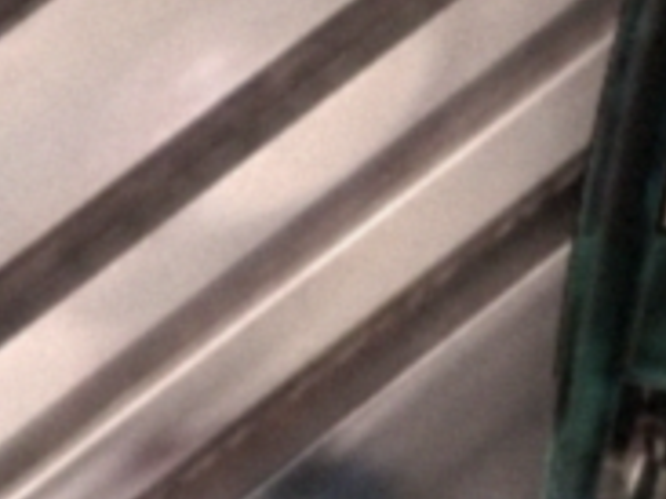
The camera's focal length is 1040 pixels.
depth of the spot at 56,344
161 millimeters.

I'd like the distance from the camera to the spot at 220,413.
153 millimeters.

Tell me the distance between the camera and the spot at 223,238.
159 millimeters.

